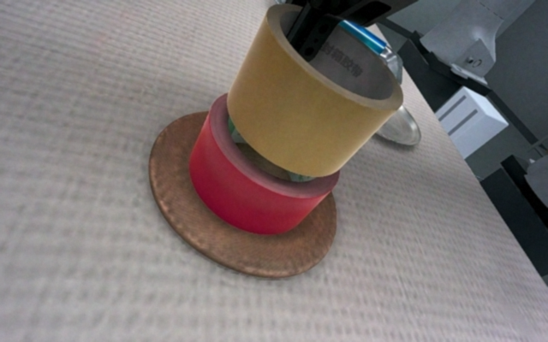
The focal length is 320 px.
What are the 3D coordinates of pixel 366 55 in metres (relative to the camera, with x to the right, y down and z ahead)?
(0.060, -0.076, 0.209)

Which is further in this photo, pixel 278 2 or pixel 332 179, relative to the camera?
pixel 278 2

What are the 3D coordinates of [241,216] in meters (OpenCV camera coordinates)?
(-0.021, 0.030, 0.207)

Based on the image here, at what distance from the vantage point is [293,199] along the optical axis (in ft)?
0.64

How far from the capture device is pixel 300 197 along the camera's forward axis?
0.20 m

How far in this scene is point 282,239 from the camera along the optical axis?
228 mm

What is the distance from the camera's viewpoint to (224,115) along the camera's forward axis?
211mm

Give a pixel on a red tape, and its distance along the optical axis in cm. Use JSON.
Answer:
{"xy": [271, 201], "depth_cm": 19.3}

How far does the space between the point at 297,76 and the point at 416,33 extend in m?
0.91

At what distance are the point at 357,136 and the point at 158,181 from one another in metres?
0.13

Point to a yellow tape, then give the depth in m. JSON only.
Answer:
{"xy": [330, 94], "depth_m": 0.149}

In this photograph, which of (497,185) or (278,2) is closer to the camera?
(278,2)

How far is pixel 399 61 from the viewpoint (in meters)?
0.63

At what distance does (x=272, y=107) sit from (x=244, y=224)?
8.5cm

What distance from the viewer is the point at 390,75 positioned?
0.651ft

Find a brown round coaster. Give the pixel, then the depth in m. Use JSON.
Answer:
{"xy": [241, 254], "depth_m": 0.205}

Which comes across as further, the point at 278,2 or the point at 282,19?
the point at 278,2

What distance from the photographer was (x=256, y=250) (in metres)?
0.21

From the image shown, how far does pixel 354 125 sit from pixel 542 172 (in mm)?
529

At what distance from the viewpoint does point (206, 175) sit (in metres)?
0.20
